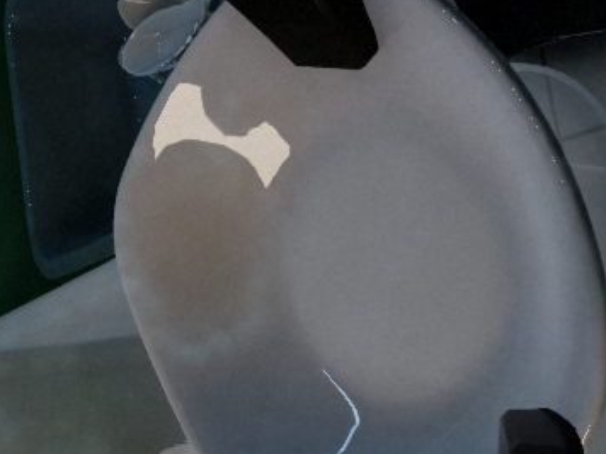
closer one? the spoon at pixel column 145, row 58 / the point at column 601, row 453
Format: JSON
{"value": "point at column 601, row 453"}
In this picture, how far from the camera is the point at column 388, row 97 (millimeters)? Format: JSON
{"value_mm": 189}
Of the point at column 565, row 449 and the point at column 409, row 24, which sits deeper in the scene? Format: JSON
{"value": "point at column 409, row 24"}
